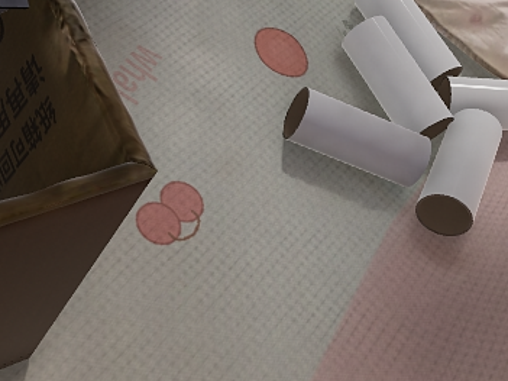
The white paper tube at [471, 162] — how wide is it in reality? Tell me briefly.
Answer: 0.039 m wide.
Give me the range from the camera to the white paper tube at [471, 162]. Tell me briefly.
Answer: Depth: 0.633 m.
